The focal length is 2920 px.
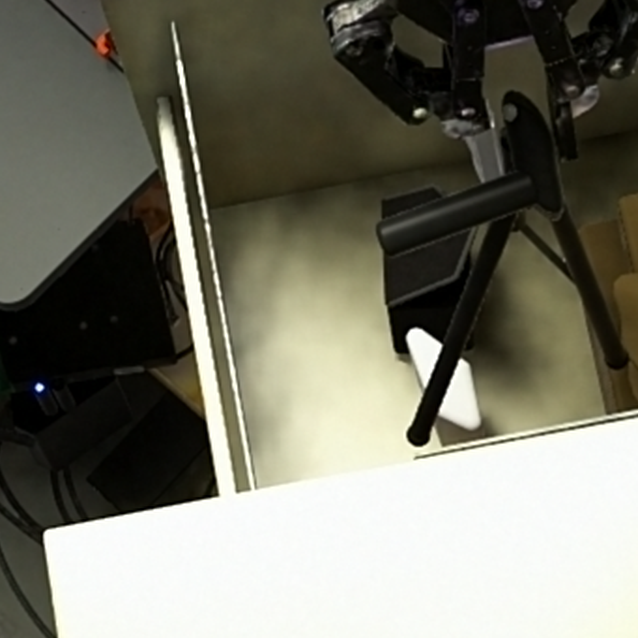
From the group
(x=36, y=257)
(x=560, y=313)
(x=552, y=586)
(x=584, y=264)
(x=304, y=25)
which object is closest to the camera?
(x=552, y=586)

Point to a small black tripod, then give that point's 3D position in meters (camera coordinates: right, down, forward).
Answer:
[397, 232], at (0.032, -0.035, 1.185)

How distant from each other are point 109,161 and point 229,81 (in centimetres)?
46.4

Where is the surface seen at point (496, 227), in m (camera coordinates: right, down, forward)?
(0.075, -0.039, 1.230)

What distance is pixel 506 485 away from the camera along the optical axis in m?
0.894

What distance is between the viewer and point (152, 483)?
2.578m

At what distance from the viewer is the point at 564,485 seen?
2.927 feet

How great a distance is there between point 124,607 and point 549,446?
13.9 centimetres

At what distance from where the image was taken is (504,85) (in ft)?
4.987

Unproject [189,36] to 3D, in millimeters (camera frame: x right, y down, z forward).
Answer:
(-62, -136, 1404)

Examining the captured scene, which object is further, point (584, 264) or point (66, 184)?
point (66, 184)

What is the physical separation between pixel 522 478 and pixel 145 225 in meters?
1.673

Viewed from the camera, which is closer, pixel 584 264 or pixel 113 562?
pixel 113 562

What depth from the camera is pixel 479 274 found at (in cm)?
125.6

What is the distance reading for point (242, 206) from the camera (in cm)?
160.7

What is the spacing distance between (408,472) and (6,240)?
1034mm

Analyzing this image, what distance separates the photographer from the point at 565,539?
0.886 m

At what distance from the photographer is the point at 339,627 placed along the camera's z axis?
0.883 m
